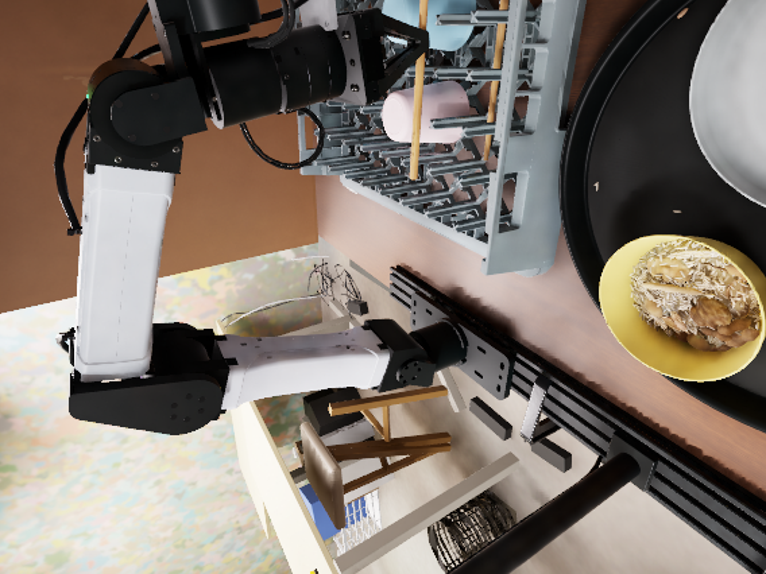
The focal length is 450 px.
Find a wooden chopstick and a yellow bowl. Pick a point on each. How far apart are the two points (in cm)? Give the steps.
Wooden chopstick: pixel (421, 64), depth ≈ 41.6 cm
Yellow bowl: pixel (642, 342), depth ≈ 39.9 cm
Difference across the image ≈ 32.1 cm
Depth difference = 41.6 - 39.9 = 1.7 cm
Straight-line distance = √(difference across the image² + depth difference²) = √(32.1² + 1.7²) = 32.1 cm
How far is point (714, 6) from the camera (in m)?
0.331
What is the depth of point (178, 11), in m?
0.288
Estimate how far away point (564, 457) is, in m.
1.493
